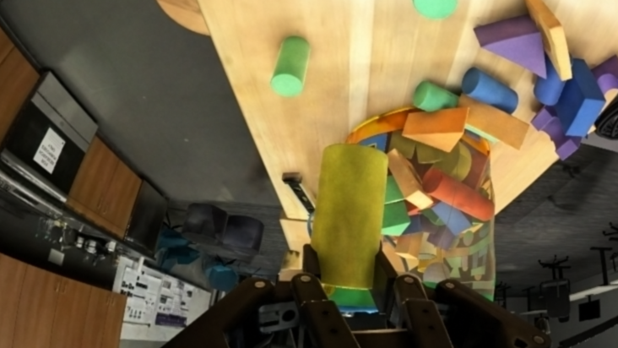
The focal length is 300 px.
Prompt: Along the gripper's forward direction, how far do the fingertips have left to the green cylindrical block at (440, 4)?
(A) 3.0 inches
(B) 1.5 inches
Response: A

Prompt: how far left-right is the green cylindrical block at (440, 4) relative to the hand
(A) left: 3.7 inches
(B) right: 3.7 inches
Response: B

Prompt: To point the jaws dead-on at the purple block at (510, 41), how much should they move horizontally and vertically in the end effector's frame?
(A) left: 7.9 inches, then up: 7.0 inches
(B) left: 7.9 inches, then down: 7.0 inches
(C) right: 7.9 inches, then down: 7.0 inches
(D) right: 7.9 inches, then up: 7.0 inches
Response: D

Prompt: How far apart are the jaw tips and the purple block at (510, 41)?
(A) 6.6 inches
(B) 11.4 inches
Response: B

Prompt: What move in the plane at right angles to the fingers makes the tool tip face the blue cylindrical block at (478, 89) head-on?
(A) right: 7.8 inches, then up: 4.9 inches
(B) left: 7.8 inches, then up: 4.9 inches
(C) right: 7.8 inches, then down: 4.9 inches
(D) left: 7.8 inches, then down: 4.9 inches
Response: A

